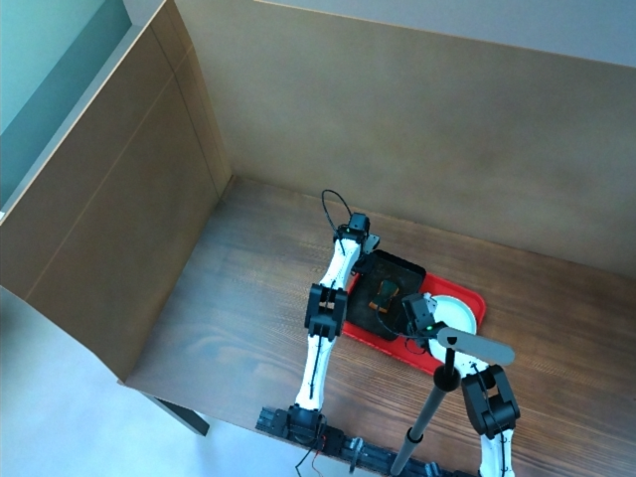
Q: What's the camera's distance to the spot at (97, 298)? I need it in m. Reply in plain English.
A: It's about 1.31 metres away.
Q: The spot at (209, 33) is how far from the camera? I need it in m. Reply in plain English.
A: It's roughly 1.38 metres from the lens.
Q: please estimate depth for the spot at (323, 106)
I need it in m. Reply in plain English.
A: The depth is 1.47 metres.
Q: I'm trying to figure out if the spot at (424, 209) or the spot at (285, 472) is closer to the camera. Which? Reply in plain English.
A: It's the spot at (424, 209).
Q: Please report the distance between the lens and the spot at (570, 367). I need it in m. Reply in plain English.
A: Approximately 1.52 metres.
Q: Let me know the depth of the spot at (445, 247). I need it in m. Reply in plain English.
A: 1.74 metres or so.
